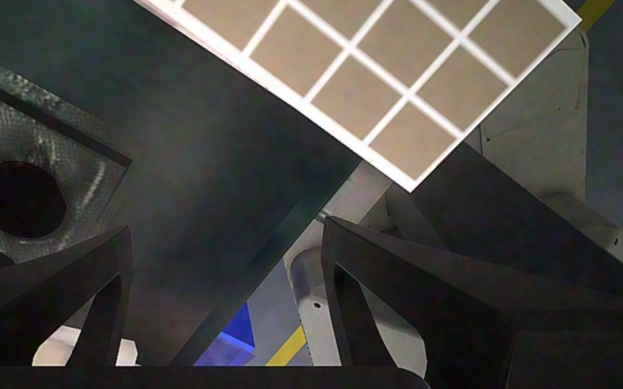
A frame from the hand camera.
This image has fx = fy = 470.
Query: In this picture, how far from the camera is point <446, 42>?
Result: around 196mm
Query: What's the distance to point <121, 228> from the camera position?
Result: around 114mm
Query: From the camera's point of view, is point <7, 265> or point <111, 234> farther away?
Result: point <7, 265>
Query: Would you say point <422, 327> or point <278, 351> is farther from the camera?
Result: point <278, 351>
